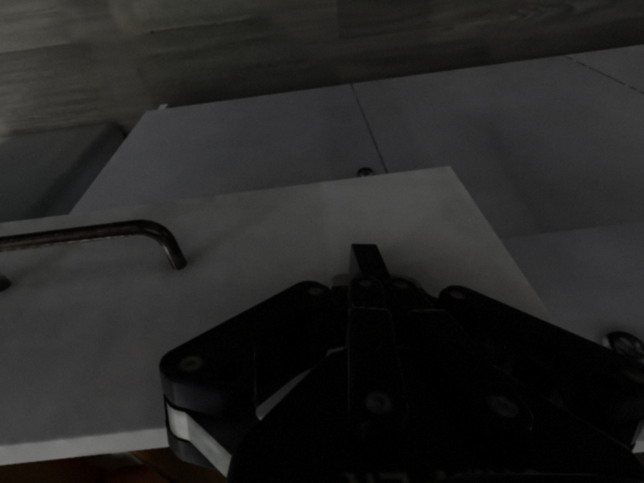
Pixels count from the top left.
Estimate how far from the lens the point at (494, 225) is. No need to be exact. Answer: 39cm
Estimate how far from the lens the point at (101, 238) is. No need to be exact. Answer: 18cm
Estimate how far from the lens the point at (29, 121) is. No need to be exact. Answer: 84cm
Estimate how far from the lens the point at (365, 29) is. No need to be exact. Answer: 77cm
